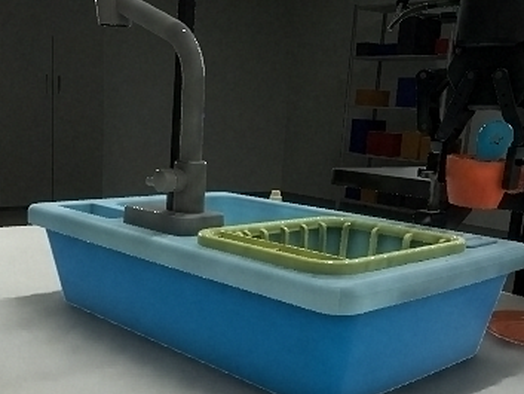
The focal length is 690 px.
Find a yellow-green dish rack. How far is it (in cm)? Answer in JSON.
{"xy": [302, 259], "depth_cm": 43.5}
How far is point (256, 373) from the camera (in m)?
0.499
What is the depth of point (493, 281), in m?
0.557
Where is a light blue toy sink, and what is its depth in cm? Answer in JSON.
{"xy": [161, 223], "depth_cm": 55.1}
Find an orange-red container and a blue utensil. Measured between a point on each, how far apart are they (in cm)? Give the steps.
Orange-red container: at (478, 185), depth ≈ 61.6 cm
Blue utensil: at (506, 131), depth ≈ 57.6 cm
Gap in the image plane ≈ 4.0 cm
Depth gap = 61.6 − 57.6 = 4.0 cm
Total distance = √(gap in the image plane² + depth gap²) = √(4.0² + 4.0²) = 5.7 cm
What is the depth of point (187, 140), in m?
0.543
